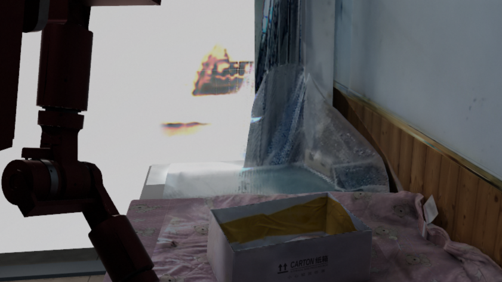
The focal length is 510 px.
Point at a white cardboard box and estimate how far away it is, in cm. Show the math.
Location: (262, 275)
Edges: (207, 260), (371, 234)
Apparent size = sqrt((371 - 207)^2 + (260 - 234)^2) = 166 px
True size: about 37.7 cm
Distance = focal length * true size / apparent size = 510 * 37.7 / 166 = 115.8 cm
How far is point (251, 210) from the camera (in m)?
1.250
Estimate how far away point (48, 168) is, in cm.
74.1
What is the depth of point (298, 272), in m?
1.079
